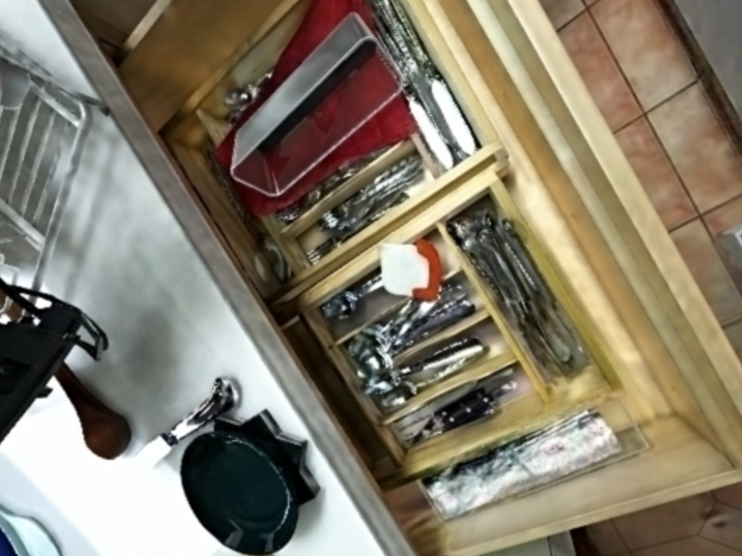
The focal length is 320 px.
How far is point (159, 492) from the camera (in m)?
0.380
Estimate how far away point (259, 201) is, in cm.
43.5
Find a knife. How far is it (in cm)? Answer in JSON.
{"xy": [468, 145], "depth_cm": 38.9}
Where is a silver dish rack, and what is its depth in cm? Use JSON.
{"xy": [45, 243], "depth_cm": 31.1}
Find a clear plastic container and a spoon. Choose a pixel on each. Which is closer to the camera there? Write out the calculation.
Clear plastic container: at (324, 69), depth ≈ 31.5 cm
Spoon: at (111, 437), depth ≈ 37.2 cm
Depths: 31.5 < 37.2
Answer: clear plastic container
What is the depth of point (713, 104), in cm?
89.1
